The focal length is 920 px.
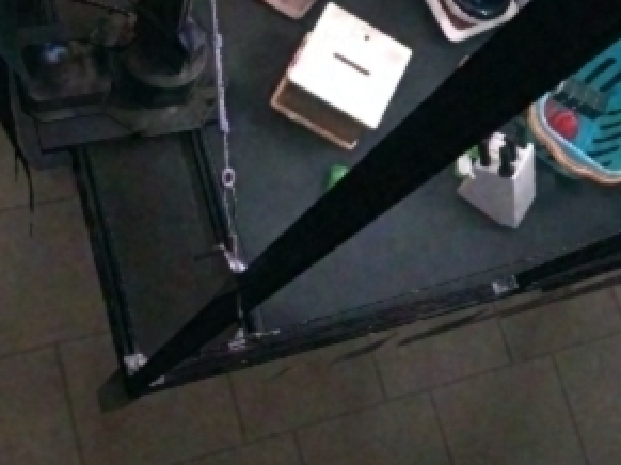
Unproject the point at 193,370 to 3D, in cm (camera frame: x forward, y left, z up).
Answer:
(127.2, 16.1, -18.8)

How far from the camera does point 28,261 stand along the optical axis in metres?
2.004

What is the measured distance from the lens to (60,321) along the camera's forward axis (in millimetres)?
1994

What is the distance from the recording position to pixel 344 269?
54.78 inches

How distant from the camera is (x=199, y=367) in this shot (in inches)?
50.23

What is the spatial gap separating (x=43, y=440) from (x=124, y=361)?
79.6 cm

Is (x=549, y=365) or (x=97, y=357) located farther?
(x=549, y=365)

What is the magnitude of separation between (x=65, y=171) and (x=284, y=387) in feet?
2.280

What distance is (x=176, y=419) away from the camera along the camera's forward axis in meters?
2.016

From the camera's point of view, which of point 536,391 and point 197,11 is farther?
point 536,391

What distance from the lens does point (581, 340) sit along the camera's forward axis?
7.710 ft

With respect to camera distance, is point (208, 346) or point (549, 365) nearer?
point (208, 346)

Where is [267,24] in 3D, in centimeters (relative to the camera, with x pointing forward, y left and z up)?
(145.3, 6.8, 33.1)

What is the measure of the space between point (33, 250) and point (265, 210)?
83.5cm

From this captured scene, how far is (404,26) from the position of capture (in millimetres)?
1525

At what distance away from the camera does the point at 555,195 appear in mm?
1531

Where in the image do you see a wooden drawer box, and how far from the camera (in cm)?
(333,111), 136.2 cm

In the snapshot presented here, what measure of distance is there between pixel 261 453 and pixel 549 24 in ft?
6.133
